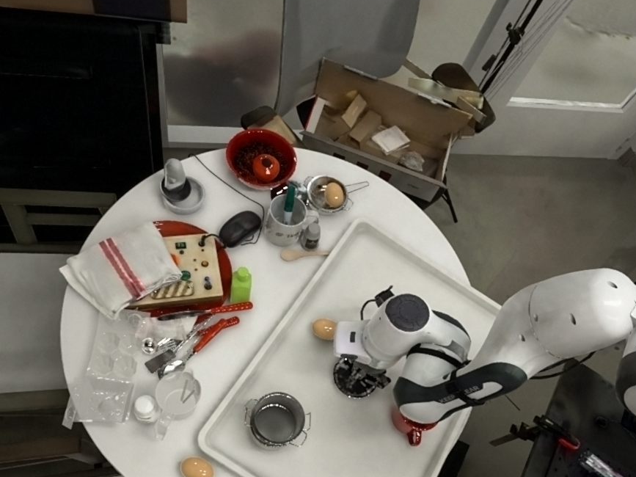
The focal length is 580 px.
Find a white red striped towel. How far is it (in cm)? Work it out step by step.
Pixel: (119, 258)
Endpoints: (79, 293), (167, 246)
Size in pixels = √((167 - 79)² + (293 - 246)²) = 100 px
Real size ≈ 19.8 cm
Depth = focal length × real size / size in pixels = 580 × 19.8 / 100 = 114.8 cm
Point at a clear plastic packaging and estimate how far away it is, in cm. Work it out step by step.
Pixel: (94, 392)
Endpoints: (88, 365), (137, 377)
Size in pixels = √((137 - 88)² + (377 - 365)²) = 50 px
Real size ≈ 9.2 cm
Depth = focal length × real size / size in pixels = 580 × 9.2 / 50 = 106.7 cm
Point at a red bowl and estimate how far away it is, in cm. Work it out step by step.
Pixel: (271, 141)
Endpoints: (236, 133), (285, 181)
Size in pixels = √((285 - 236)² + (181 - 133)²) = 69 px
Real size ≈ 16.5 cm
Depth = focal length × real size / size in pixels = 580 × 16.5 / 69 = 138.7 cm
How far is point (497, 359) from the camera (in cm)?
79.1
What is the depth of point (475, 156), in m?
2.599
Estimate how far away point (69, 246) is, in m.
1.535
